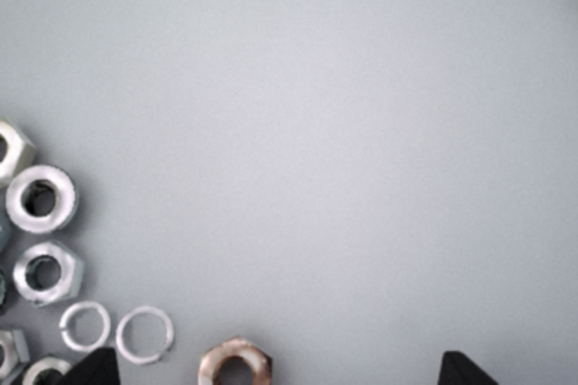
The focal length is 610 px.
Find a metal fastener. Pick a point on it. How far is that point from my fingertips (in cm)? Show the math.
Where the fingertips would meet: pixel (280, 375), depth: about 10.8 cm
Metal fastener: pixel (16, 196), depth: about 13.8 cm
Forward = object depth - fingertip depth = 13.8 - 10.8 = 3.0 cm
Right of the fingertips: about -6.1 cm
Down from the fingertips: about -3.1 cm
Distance = sqrt(forward^2 + right^2 + down^2) = sqrt(3.0^2 + (-6.1)^2 + (-3.1)^2) = 7.5 cm
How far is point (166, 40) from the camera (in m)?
0.156
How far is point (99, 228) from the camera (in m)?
0.146
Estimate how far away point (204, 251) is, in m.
0.145
